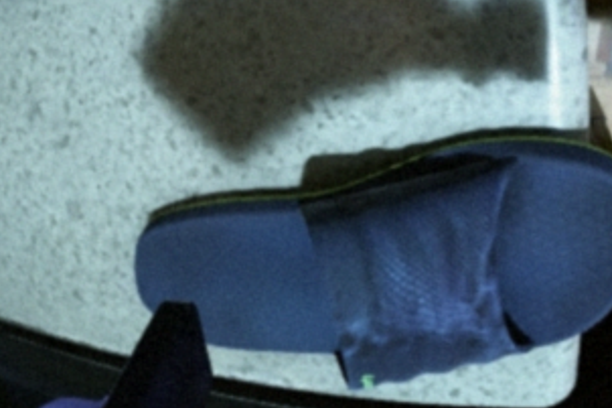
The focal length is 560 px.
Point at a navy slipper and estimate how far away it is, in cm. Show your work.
Position in the image: (527, 230)
Opposite edges: (373, 174), (420, 375)
Span in the image = √((420 − 373)² + (375 − 174)²) = 206 px
Physical span ≈ 9.2 cm
Distance from the camera = focal length × physical span / span in the image = 560 × 9.2 / 206 = 25.0 cm
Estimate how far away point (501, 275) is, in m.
0.249
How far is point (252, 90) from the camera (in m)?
0.268
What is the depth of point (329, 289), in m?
0.202
